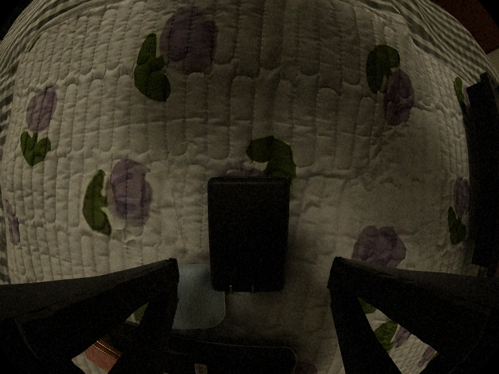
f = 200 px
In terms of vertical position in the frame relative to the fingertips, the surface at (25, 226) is further up.
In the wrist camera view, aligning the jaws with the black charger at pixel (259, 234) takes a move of 0.4 cm to the right and 0.3 cm up.
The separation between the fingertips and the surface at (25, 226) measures 22.0 cm.
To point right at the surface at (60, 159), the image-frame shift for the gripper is up.
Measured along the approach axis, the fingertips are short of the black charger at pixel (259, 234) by 3.2 cm.
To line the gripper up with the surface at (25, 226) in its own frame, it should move 21.8 cm to the left and 1.1 cm down.
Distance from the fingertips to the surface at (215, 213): 4.1 cm.
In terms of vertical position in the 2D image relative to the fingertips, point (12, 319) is further down.
